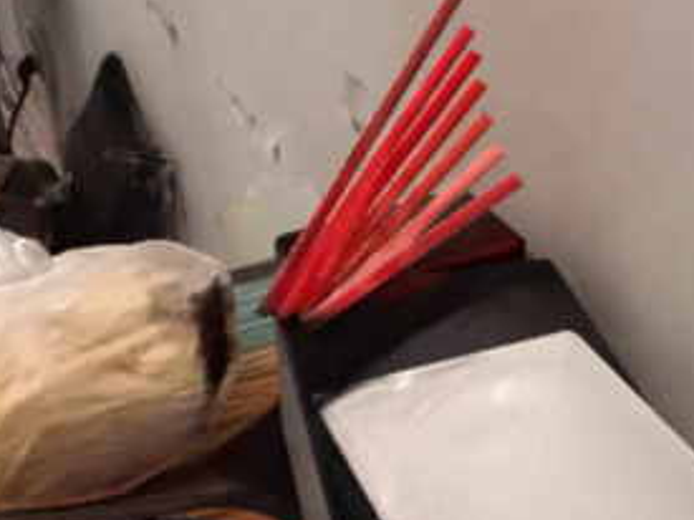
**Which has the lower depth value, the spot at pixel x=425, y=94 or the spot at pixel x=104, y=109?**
The spot at pixel x=425, y=94

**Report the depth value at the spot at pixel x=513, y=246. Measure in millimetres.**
482 millimetres

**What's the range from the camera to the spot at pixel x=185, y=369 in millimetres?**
434 millimetres

